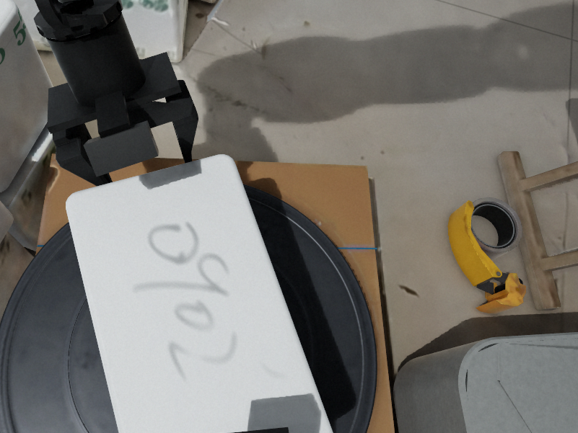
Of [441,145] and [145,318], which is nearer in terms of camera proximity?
[145,318]

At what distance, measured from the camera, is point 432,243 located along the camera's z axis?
851mm

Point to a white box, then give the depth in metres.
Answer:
(203,243), 0.420 metres

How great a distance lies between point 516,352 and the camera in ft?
1.78

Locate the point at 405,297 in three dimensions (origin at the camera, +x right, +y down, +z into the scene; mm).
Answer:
(175, 121, 813)

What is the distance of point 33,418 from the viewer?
515 mm

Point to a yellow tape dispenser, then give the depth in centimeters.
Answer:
(475, 253), 79.3 centimeters

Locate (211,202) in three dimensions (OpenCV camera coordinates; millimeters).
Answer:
(-63, -11, 433)

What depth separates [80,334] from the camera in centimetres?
54.8

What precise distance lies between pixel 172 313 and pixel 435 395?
31.9 centimetres

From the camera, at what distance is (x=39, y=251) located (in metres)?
0.57

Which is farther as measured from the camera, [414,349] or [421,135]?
[421,135]

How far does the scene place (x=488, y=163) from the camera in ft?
3.02

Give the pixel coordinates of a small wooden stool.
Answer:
(526,210)

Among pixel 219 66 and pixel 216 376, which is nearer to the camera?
pixel 216 376

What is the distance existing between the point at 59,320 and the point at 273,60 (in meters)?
0.58

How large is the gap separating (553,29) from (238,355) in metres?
0.98

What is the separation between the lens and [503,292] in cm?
78.5

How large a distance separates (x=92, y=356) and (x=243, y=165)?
280 mm

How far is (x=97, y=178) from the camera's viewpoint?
1.414 ft
